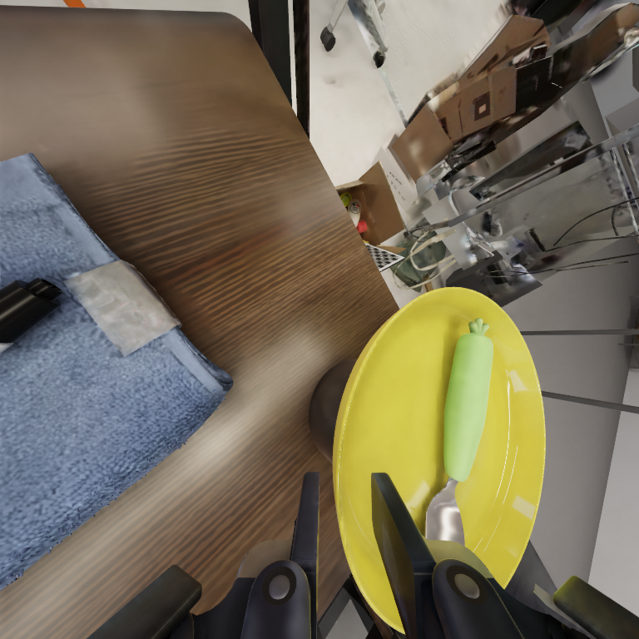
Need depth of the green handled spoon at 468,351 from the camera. 13.4 centimeters
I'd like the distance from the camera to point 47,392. 9.9 centimeters
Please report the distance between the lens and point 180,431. 12.2 centimeters
